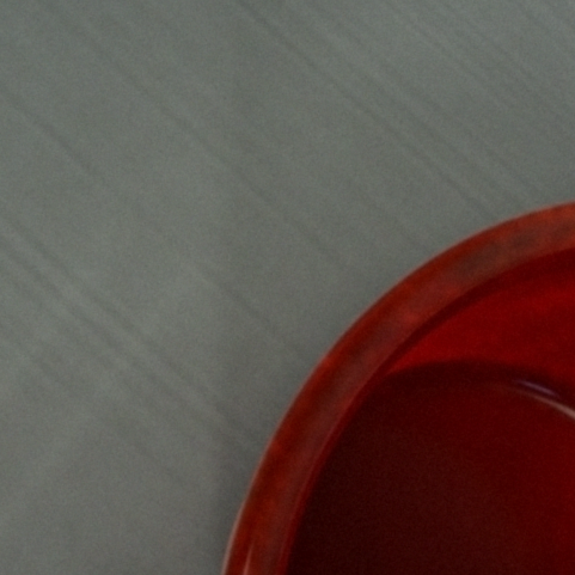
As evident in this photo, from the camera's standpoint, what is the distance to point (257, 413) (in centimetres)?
18.4

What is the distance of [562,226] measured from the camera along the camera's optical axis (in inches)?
4.30

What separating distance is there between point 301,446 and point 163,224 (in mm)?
93

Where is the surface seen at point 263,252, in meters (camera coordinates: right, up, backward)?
(-0.004, 0.006, -0.190)

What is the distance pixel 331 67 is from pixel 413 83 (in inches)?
0.59

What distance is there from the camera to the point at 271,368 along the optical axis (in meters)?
0.186

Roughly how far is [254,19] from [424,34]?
3.2cm

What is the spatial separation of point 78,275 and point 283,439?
9.1 centimetres

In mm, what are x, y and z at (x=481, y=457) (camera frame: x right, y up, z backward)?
(32, -28, -185)

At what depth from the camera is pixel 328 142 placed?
0.195 meters

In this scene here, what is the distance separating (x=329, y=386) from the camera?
0.103 meters

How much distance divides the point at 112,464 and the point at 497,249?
92mm

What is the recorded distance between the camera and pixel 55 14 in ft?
0.636

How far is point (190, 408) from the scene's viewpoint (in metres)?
0.183

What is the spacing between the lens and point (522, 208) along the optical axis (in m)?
0.197

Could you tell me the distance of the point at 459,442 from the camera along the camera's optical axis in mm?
185

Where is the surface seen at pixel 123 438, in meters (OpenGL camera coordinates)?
(-0.026, -0.024, -0.180)

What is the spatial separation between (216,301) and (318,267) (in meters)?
0.018
